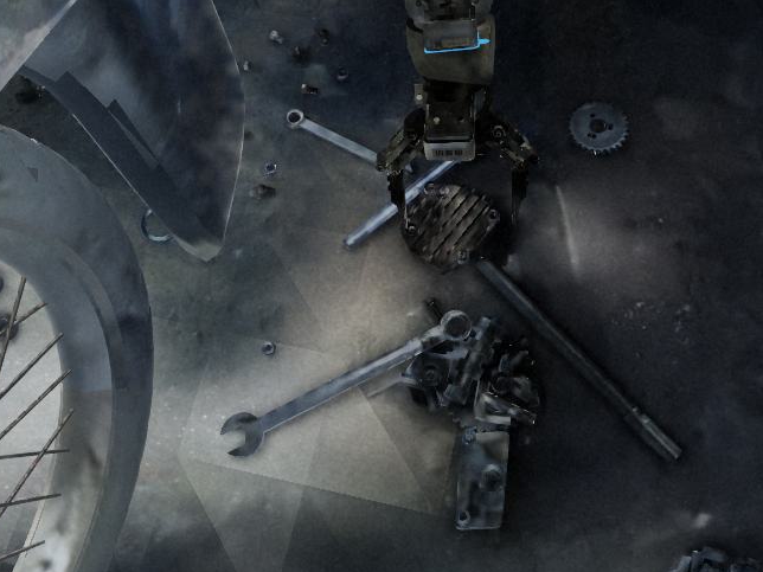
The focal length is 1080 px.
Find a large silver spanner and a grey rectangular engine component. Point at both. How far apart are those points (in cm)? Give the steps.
Large silver spanner: pixel (377, 365), depth ≈ 96.7 cm
Grey rectangular engine component: pixel (488, 455), depth ≈ 93.6 cm
Difference in the image plane ≈ 12.2 cm
Depth difference = 96.7 - 93.6 = 3.1 cm
Straight-line distance = √(difference in the image plane² + depth difference²) = √(12.2² + 3.1²) = 12.6 cm
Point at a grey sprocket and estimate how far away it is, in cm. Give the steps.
Position in the image: (576, 126)
Edge pixels: (566, 121), (628, 133)
Size in pixels = √((628 - 566)² + (133 - 121)²) = 63 px
Actual size ≈ 6.3 cm
Depth = focal length × actual size / size in pixels = 1080 × 6.3 / 63 = 108.0 cm
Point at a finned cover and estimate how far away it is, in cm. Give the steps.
Position in the image: (455, 225)
Edge pixels: (424, 263), (469, 191)
Size in pixels = √((469 - 424)² + (263 - 191)²) = 85 px
Actual size ≈ 8.6 cm
Depth = focal length × actual size / size in pixels = 1080 × 8.6 / 85 = 109.3 cm
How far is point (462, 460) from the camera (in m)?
0.936
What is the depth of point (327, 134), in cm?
109.6
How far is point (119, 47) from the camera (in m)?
0.568
